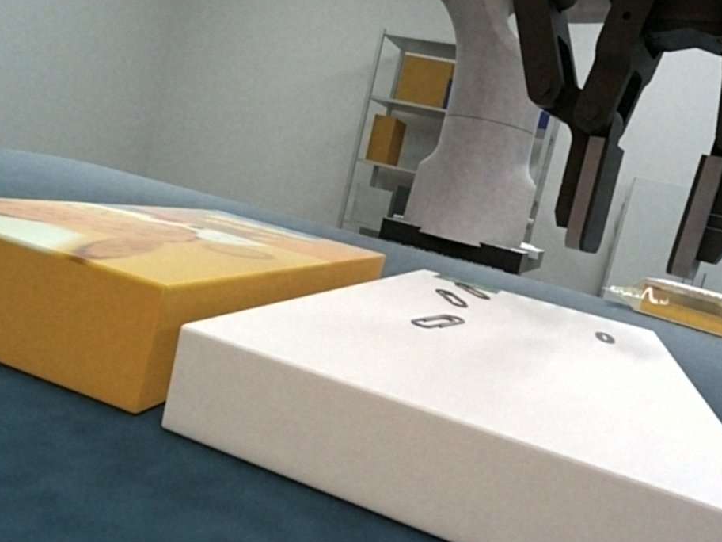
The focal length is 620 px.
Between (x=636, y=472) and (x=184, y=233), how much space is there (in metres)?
0.15

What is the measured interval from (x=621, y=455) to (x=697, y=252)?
0.10m

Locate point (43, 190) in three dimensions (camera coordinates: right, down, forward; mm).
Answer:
(-225, -57, 451)

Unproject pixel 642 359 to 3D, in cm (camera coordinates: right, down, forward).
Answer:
(9.3, 2.9, 19.8)

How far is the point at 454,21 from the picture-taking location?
713 millimetres

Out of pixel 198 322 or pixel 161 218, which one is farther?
pixel 161 218

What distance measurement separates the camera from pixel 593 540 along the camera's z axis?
0.10m

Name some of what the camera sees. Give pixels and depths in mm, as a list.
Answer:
- plastic wrapped bread [641,299]: 535 mm

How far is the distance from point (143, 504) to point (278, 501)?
2.2 cm

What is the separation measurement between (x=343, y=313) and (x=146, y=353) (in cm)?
5.5

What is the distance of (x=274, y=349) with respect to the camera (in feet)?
0.40

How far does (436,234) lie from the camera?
0.69m

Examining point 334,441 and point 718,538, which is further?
point 334,441

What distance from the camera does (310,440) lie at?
0.12 metres

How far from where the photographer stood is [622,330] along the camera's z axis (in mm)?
252

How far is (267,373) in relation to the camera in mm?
118

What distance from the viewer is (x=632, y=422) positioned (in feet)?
0.41

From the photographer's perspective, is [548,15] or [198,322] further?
[548,15]
